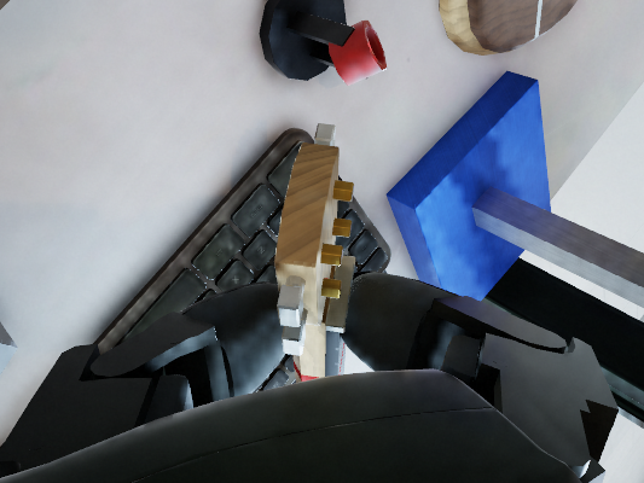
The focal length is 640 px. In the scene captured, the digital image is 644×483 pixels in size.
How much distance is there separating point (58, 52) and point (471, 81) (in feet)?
0.831

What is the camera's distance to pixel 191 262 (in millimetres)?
293

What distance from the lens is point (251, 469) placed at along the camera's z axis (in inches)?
2.49

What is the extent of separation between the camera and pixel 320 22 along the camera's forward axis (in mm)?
264

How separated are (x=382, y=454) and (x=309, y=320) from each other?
0.243ft

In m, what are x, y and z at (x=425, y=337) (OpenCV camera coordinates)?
(0.022, 0.021, 0.138)

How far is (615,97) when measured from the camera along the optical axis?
1.777 ft

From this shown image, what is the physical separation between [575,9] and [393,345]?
38.3 cm

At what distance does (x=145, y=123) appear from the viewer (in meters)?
0.257

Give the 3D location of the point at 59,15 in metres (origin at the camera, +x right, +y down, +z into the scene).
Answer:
(-0.089, -0.077, 0.218)

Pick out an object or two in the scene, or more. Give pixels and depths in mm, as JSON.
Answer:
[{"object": "mic stand", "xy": [294, 39], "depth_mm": 279}]

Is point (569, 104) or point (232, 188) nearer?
point (232, 188)

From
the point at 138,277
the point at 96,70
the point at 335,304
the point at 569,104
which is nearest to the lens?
the point at 335,304

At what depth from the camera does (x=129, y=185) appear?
0.866ft

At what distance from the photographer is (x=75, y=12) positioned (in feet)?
0.724

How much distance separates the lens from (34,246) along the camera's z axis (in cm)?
24.7

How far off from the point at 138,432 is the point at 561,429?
0.056 meters

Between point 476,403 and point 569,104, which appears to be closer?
point 476,403
